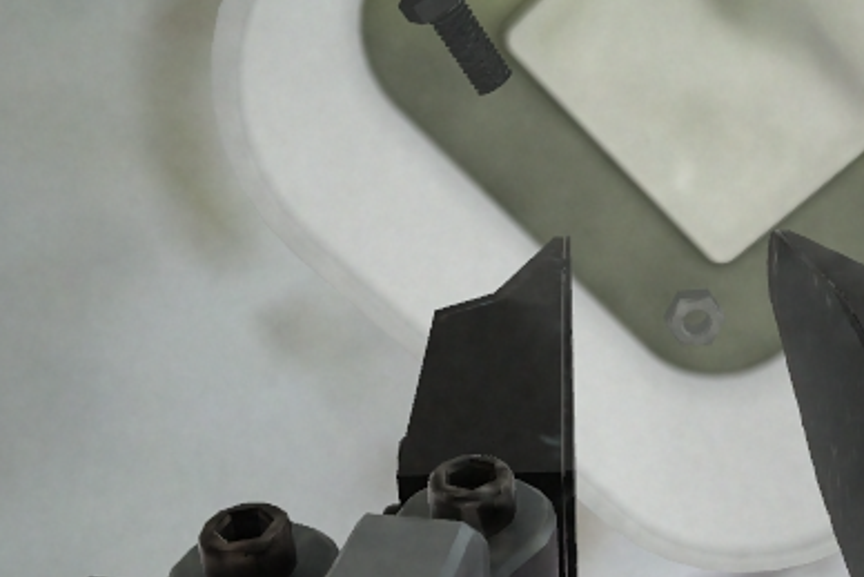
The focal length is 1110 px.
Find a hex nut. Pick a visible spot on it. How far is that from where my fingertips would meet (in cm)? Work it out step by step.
Where the fingertips would meet: at (669, 255), depth: about 13.2 cm
Hex nut: at (709, 333), depth: about 21.2 cm
Forward = object depth - fingertip depth = 21.2 - 13.2 = 8.0 cm
Right of the fingertips: about 1.4 cm
Down from the fingertips: about 0.7 cm
Total distance = sqrt(forward^2 + right^2 + down^2) = sqrt(8.0^2 + 1.4^2 + 0.7^2) = 8.2 cm
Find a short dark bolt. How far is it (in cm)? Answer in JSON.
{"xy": [468, 38], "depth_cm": 18.2}
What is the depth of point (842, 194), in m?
0.204
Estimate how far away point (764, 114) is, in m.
0.194
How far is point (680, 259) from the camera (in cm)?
21.0
